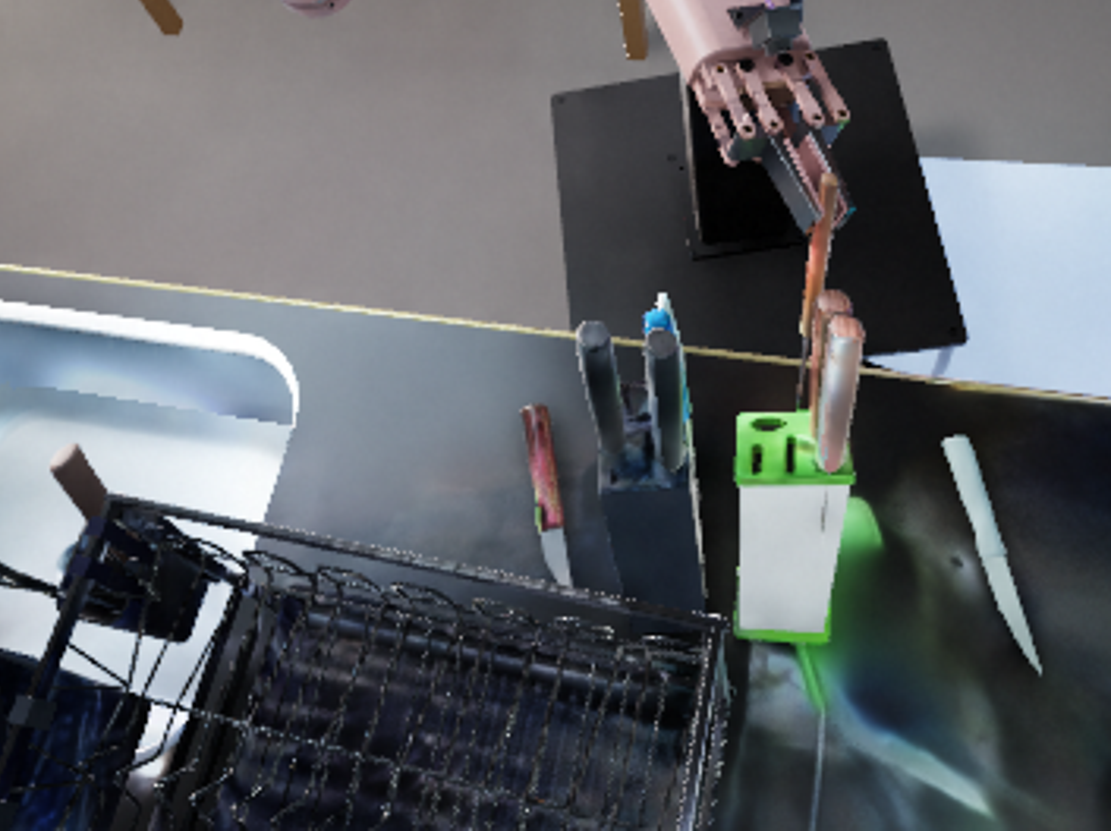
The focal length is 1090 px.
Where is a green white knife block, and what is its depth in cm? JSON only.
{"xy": [775, 536], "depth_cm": 74.9}
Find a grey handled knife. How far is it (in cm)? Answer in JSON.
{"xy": [1002, 580], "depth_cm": 83.6}
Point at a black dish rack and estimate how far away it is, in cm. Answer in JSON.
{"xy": [722, 697], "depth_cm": 75.6}
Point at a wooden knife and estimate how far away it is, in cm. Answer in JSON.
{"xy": [823, 247], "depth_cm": 66.6}
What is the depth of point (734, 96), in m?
0.675
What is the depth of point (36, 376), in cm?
125.5
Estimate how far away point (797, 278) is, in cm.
163.8
